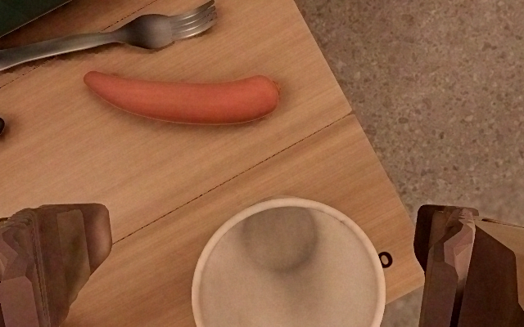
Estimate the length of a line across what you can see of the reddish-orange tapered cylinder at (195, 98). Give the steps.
Actual span ≈ 12.9 cm
Edges: (99, 96), (278, 100)
Apparent span = √((278 - 99)² + (100 - 96)²) = 179 px
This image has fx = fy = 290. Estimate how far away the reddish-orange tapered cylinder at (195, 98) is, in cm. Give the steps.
Depth = focal length × actual span / apparent span = 290 × 12.9 / 179 = 20.9 cm
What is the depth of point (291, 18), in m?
0.228
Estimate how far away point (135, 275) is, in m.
0.236
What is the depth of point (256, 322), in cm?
16.8
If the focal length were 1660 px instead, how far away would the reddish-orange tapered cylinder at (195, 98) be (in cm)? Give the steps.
Depth = focal length × actual span / apparent span = 1660 × 12.9 / 179 = 119.6 cm
